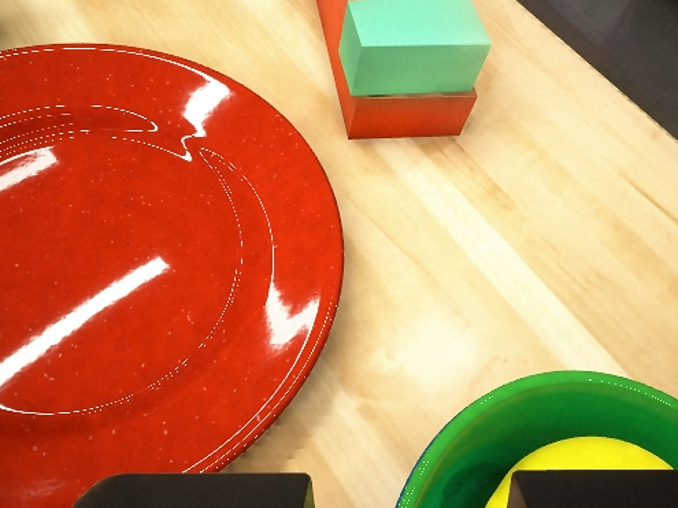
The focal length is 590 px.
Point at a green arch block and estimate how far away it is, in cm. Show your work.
Pixel: (410, 8)
Edge pixels: (342, 28), (482, 22)
Size in the image = √((482 - 342)² + (28 - 22)²) = 140 px
Actual size ≈ 7.8 cm
Depth = focal length · actual size / size in the image = 590 · 7.8 / 140 = 32.9 cm
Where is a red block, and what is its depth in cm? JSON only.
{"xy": [378, 112], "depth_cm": 34.6}
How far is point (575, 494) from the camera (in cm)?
4.7
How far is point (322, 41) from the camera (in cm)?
40.7
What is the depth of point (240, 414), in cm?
24.3
